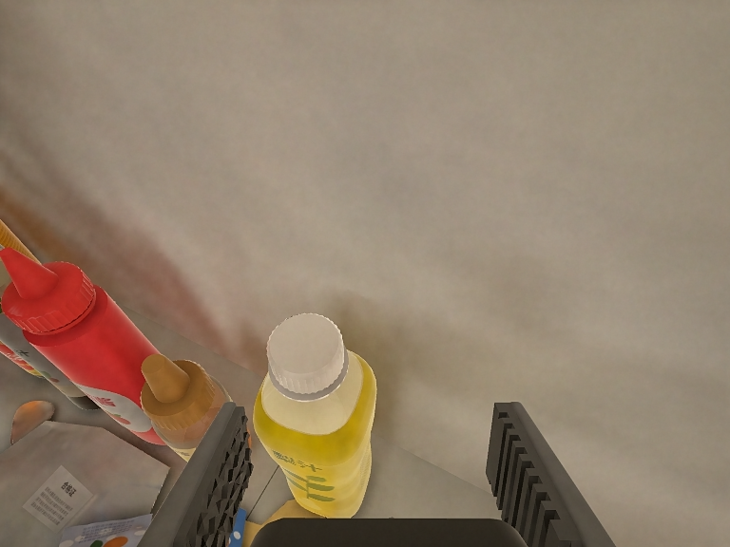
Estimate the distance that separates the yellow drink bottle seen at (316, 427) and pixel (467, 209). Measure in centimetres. approx 11.0 cm
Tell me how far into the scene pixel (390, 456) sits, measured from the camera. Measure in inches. Maybe 13.2 in.
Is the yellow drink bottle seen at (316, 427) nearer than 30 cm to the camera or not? yes
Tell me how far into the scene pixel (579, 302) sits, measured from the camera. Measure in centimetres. Roughly 14.3 cm from the viewpoint.
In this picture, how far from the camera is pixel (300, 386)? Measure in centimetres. I'd say 15.6 cm.
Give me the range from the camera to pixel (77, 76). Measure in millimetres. 185 mm from the camera.
